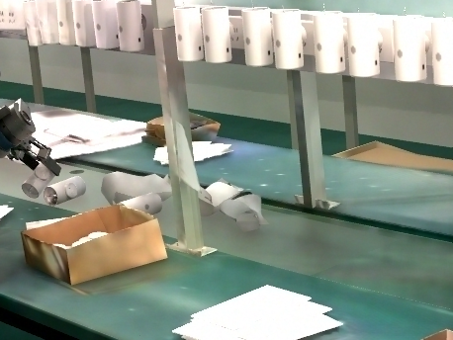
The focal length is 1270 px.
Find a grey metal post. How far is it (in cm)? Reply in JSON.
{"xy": [189, 216], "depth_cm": 234.9}
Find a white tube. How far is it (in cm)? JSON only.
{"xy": [37, 187], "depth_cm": 281.4}
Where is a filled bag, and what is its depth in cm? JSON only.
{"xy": [241, 212], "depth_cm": 246.5}
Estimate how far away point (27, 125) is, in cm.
230.0
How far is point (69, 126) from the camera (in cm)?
342.4
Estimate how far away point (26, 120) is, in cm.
229.9
